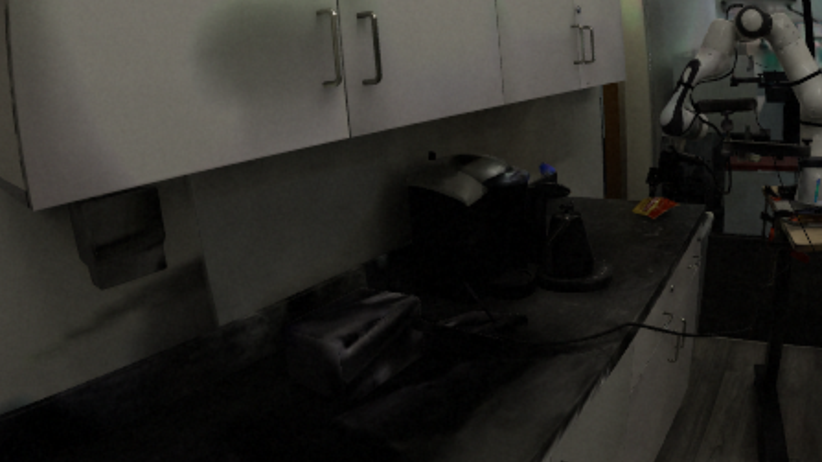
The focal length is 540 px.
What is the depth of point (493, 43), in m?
1.109
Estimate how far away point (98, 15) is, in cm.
48.4
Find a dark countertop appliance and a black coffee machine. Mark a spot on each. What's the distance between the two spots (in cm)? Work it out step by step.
Dark countertop appliance: pixel (319, 343), depth ≈ 84.5 cm
Black coffee machine: pixel (468, 219), depth ≈ 118.7 cm
Gap across the image ≈ 31.6 cm
Depth gap = 118.7 - 84.5 = 34.2 cm
Total distance = sqrt(gap across the image^2 + depth gap^2) = sqrt(31.6^2 + 34.2^2) = 46.6 cm
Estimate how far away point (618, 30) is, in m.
1.798
